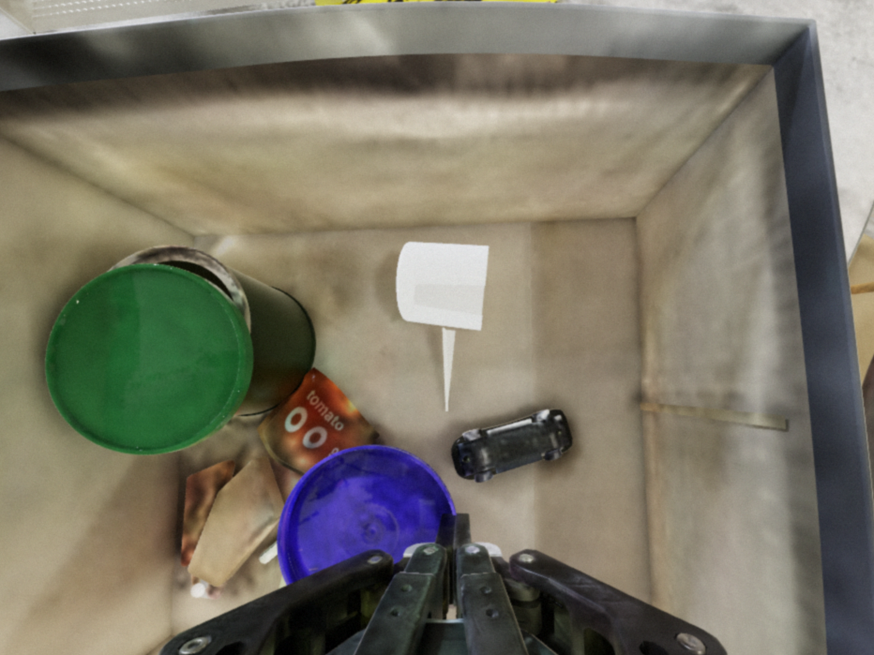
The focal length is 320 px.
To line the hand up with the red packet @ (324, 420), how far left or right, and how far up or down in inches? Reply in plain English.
To point right at the red packet @ (324, 420), I need to shift 3.3 inches left and 2.1 inches up.
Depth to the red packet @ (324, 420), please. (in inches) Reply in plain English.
From the viewpoint of this photo, the red packet @ (324, 420) is 7.9 inches away.
